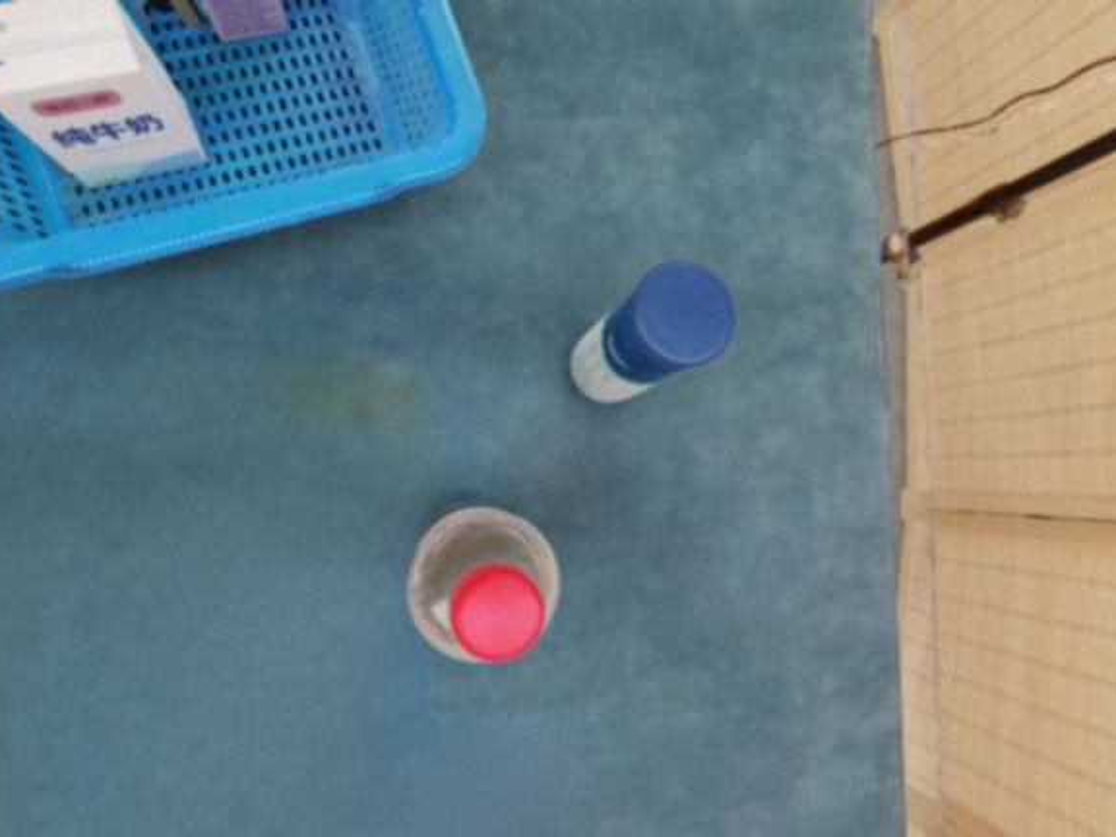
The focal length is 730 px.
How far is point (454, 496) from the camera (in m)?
0.469
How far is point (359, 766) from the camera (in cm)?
44.1
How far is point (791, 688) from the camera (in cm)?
52.6
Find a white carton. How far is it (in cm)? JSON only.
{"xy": [92, 124], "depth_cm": 36.4}
